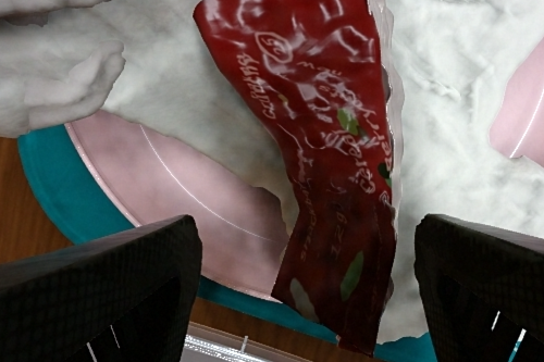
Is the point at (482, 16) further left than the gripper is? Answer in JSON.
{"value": false}
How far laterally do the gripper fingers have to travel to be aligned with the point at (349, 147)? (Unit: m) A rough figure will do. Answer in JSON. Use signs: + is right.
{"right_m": 0.01}
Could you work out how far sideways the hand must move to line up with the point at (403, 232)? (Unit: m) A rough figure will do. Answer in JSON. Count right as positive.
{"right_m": 0.03}
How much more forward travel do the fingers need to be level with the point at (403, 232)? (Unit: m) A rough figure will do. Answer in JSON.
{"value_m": 0.03}
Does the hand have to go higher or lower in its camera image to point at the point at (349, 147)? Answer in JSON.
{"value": "up"}
